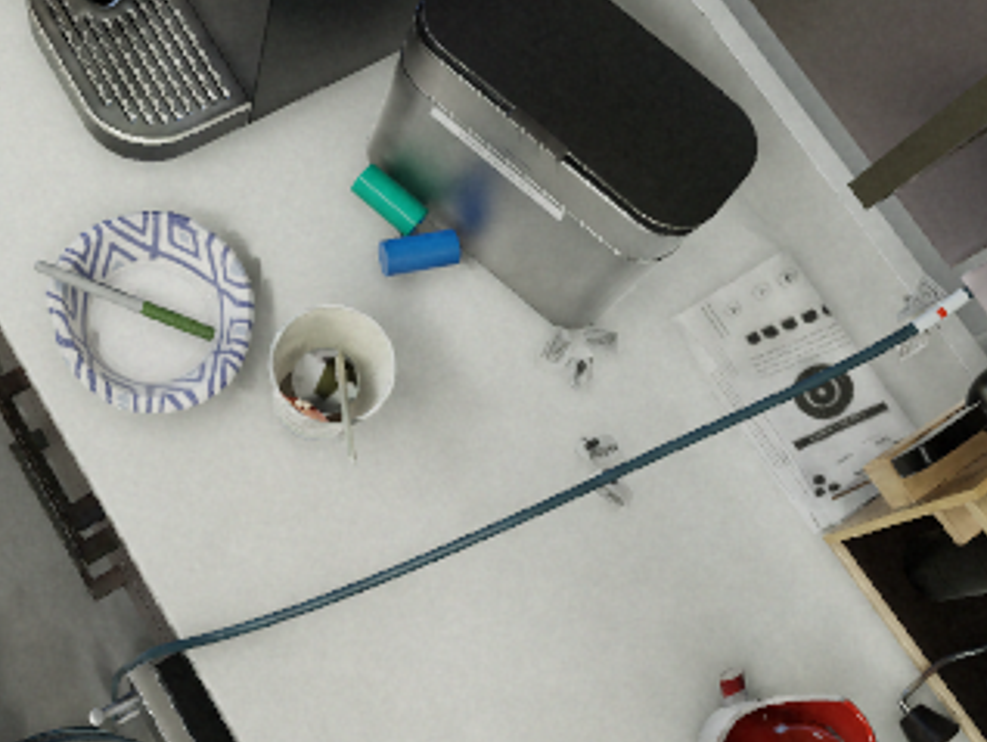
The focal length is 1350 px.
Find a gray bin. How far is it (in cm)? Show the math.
Location: (510, 131)
Edges: (413, 17), (679, 243)
Span in the image = √((679 − 413)² + (243 − 17)²) = 349 px
True span ≈ 23.4 cm
Distance = focal length × true span / span in the image = 1350 × 23.4 / 349 = 90.5 cm
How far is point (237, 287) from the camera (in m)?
1.029
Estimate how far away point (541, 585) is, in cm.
102.1
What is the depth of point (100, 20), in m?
1.078
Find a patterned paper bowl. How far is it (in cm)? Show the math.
Location: (141, 259)
Edges: (126, 214), (179, 409)
Span in the image = √((179 − 126)² + (409 − 214)²) = 202 px
True span ≈ 15.7 cm
Distance = focal length × true span / span in the image = 1350 × 15.7 / 202 = 104.9 cm
